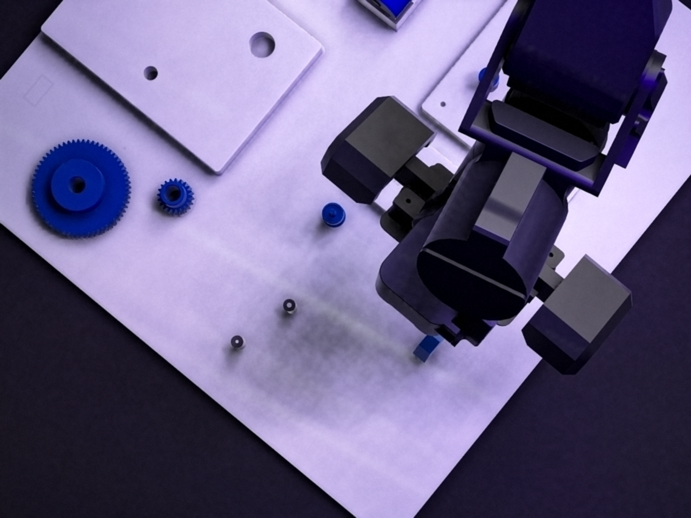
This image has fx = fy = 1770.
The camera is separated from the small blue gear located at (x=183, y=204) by 112.0cm.
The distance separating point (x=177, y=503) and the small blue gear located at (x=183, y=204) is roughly 18.8cm.
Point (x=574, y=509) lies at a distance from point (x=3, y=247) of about 39.9cm.
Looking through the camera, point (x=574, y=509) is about 110.4cm away.
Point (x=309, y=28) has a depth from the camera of 114.0cm.
